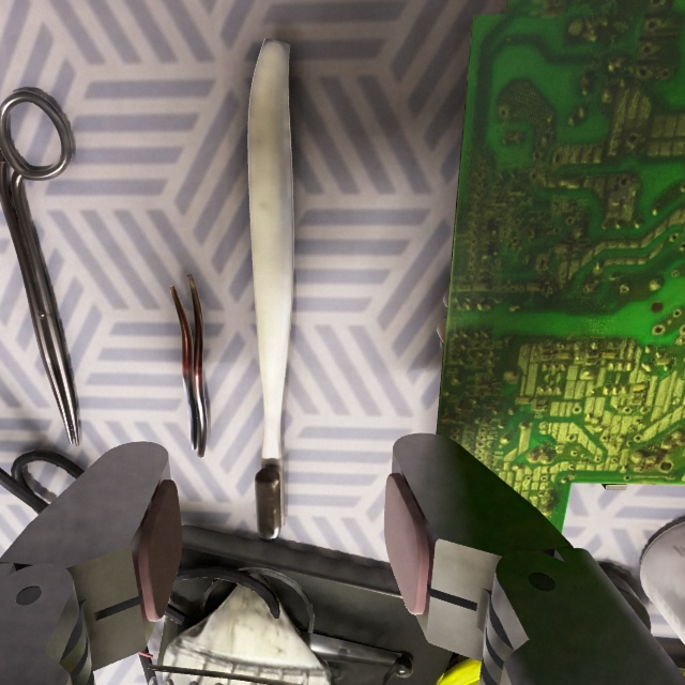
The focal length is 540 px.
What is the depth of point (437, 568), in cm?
12.7
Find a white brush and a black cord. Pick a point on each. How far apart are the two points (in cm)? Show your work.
White brush: pixel (268, 84), depth: about 18.7 cm
Black cord: pixel (17, 489), depth: about 22.6 cm
Offset in the image plane: about 18.3 cm
Depth offset = 22.6 - 18.7 = 3.9 cm
Distance = sqrt(offset in the image plane^2 + depth offset^2) = sqrt(18.3^2 + 3.9^2) = 18.7 cm
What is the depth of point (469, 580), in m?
0.125
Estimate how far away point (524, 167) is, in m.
0.161
